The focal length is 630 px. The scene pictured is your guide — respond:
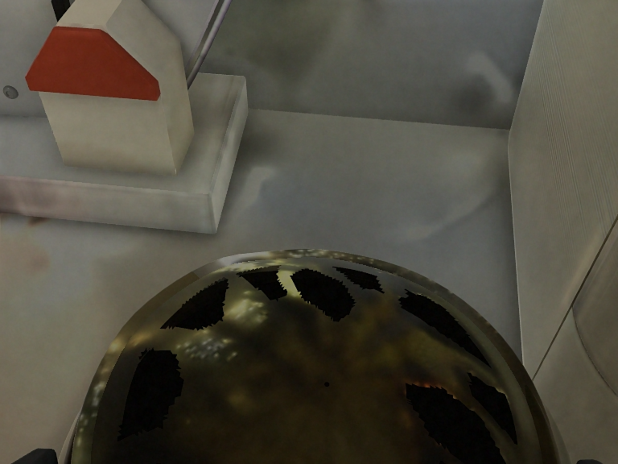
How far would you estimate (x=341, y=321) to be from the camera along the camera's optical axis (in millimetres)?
105

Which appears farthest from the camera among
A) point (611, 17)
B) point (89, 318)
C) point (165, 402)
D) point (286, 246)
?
point (286, 246)

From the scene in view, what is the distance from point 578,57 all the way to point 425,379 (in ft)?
0.331

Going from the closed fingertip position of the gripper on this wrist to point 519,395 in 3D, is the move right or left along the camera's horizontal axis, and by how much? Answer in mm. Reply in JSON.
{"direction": "right", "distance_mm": 37}

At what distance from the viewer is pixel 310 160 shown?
0.849 ft

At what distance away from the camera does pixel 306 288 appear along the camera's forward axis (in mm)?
132

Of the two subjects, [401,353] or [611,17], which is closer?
[401,353]

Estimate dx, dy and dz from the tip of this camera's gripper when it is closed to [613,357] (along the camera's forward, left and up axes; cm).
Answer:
(1.9, -5.9, 1.7)

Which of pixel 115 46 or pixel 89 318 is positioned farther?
pixel 89 318

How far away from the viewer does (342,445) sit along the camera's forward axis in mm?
91

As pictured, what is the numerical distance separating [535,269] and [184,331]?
0.358 feet

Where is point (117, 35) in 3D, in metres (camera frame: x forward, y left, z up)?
(0.186, 0.057, 0.058)

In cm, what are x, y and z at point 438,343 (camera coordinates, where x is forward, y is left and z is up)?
(10.9, -2.2, -1.9)

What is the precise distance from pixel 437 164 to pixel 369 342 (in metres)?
0.167

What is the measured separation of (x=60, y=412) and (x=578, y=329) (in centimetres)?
14.1

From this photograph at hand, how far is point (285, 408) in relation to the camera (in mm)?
93

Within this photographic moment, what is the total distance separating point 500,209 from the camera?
240 mm

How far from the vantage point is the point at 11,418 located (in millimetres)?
180

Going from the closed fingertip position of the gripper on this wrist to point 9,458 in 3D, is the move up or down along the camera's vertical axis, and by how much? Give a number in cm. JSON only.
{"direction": "down", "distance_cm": 2.0}

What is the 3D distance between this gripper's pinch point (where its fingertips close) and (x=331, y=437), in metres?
0.017

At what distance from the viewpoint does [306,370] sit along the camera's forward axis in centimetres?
9.7

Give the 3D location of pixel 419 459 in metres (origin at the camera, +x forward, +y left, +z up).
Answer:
(0.092, -0.016, -0.033)

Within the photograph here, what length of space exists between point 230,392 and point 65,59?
13.3 centimetres

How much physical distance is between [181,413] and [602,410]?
0.088 meters

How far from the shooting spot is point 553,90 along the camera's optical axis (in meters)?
0.180

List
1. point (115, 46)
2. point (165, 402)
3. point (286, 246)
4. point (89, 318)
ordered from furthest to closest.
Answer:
point (286, 246) → point (89, 318) → point (115, 46) → point (165, 402)

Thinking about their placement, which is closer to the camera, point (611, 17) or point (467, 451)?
point (467, 451)
